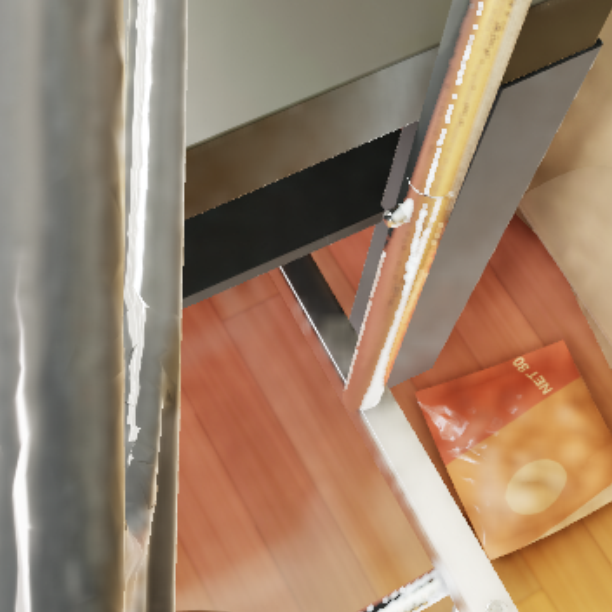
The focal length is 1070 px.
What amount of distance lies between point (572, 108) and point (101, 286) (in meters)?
0.699

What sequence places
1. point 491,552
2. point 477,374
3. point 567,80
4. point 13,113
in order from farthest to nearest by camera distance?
point 477,374, point 491,552, point 567,80, point 13,113

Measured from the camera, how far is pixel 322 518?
2.540 feet

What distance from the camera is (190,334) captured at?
826 mm

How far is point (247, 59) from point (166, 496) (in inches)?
12.13

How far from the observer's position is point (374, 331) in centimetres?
56.9

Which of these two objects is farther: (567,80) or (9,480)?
(567,80)

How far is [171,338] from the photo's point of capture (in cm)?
9.8

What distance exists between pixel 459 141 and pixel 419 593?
0.348 metres

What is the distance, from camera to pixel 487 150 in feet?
1.628

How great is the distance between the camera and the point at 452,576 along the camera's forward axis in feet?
2.103

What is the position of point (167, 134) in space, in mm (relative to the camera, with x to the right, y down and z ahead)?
(-14, -17, 106)

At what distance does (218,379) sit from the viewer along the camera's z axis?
0.812 m

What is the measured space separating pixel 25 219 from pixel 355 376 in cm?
59.9

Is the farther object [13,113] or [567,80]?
[567,80]

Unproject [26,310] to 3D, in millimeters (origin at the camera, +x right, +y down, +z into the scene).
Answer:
(-11, 0, 43)

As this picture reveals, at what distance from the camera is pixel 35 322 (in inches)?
1.69

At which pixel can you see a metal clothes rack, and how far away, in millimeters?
(489,19), 336 millimeters
